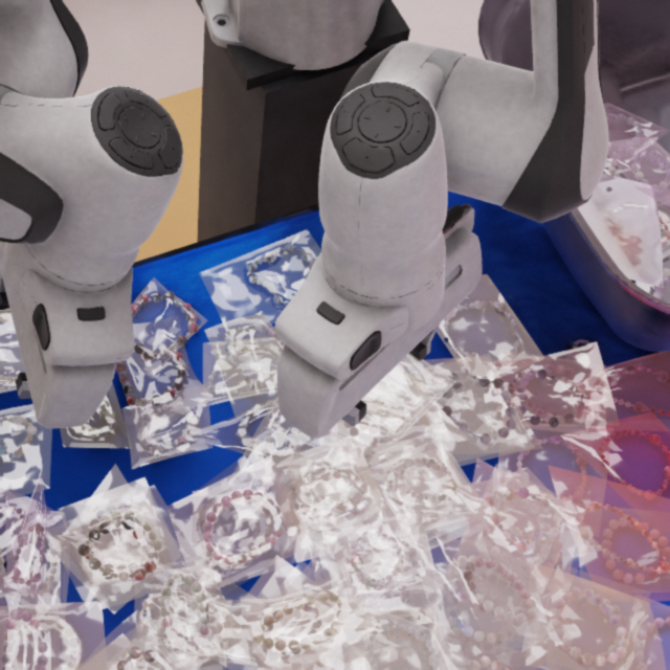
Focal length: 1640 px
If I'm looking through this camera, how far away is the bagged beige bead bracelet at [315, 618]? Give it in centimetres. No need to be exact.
The bagged beige bead bracelet at [315, 618] sits about 120 centimeters away.
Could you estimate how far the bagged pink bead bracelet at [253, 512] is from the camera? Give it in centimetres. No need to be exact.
It's 126 centimeters away.
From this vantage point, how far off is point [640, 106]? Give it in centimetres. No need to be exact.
Depth: 156 centimeters.
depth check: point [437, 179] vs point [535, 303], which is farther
Farther: point [535, 303]
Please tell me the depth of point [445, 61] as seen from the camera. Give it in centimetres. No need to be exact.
114 centimeters.
